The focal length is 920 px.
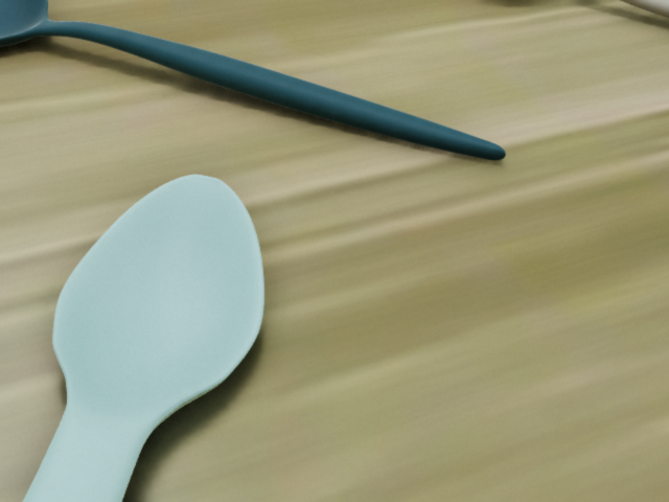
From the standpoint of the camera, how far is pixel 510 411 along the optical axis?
156mm

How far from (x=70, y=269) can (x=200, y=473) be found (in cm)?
5.7

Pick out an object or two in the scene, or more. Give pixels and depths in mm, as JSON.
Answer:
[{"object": "mint green spoon", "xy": [178, 319], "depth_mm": 166}]

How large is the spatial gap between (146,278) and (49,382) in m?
0.025

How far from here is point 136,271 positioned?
6.66 inches

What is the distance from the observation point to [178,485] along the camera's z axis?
0.463 ft

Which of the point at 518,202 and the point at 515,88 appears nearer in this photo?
the point at 518,202

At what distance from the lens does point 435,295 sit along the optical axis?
17.9 cm

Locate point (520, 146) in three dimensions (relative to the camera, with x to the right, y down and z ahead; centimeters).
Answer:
(4.6, -2.6, 22.4)

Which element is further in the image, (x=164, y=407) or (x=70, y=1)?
(x=70, y=1)

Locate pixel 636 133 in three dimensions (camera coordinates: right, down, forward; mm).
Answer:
(77, -30, 231)

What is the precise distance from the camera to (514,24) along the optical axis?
280mm

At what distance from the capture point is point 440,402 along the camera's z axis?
0.515 ft

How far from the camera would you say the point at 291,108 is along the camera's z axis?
9.01 inches

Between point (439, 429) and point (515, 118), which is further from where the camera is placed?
point (515, 118)

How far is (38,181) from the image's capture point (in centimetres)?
20.3

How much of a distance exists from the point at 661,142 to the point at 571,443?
10.6cm
